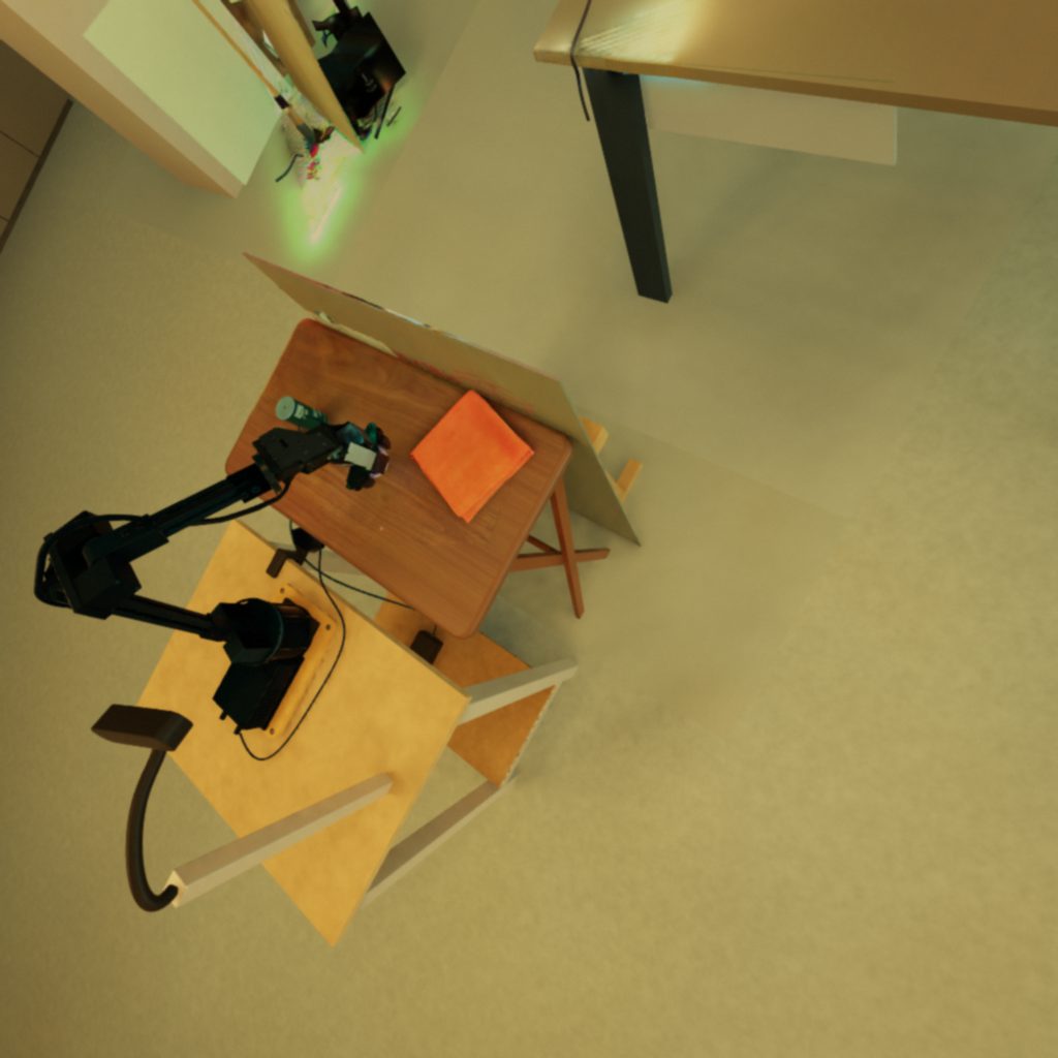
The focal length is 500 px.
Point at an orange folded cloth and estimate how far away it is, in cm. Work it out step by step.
Pixel: (453, 466)
Edge pixels: (437, 489), (502, 420)
Apparent size = sqrt((502 - 437)^2 + (489 - 420)^2) = 95 px
True size ≈ 14.4 cm
Distance = focal length * true size / apparent size = 500 * 14.4 / 95 = 75.8 cm
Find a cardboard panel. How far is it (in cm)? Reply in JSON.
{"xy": [346, 314], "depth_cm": 78.1}
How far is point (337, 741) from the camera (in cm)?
78.2
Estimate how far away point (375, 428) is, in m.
0.710
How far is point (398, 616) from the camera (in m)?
1.422
